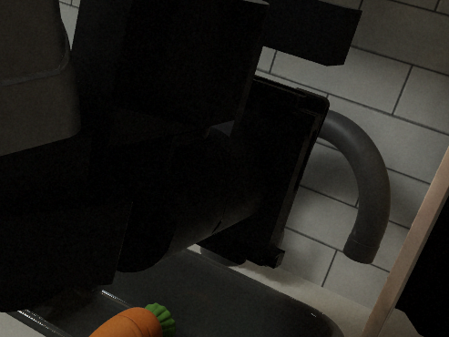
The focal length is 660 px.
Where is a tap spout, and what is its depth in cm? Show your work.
Pixel: (379, 203)
Edges: (344, 115), (375, 257)
Size in pixels = sqrt((375 - 344)**2 + (257 - 115)**2) = 145 px
Actual size ~ 9.7 cm
Depth = focal length * actual size / size in pixels = 660 * 9.7 / 145 = 44.2 cm
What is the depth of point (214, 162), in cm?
29.8
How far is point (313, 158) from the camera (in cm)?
51.4
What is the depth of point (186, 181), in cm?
27.4
